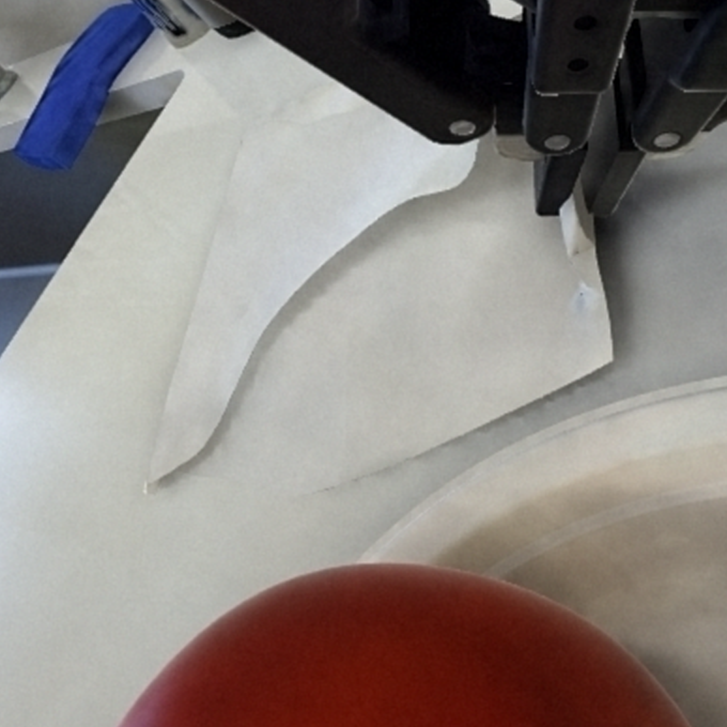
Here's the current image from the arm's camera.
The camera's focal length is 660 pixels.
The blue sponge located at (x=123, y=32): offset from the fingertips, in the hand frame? left by 245 mm, up by 203 mm, forward by 192 mm
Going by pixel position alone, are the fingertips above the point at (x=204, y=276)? yes
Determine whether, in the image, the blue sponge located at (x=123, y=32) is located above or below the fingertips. above
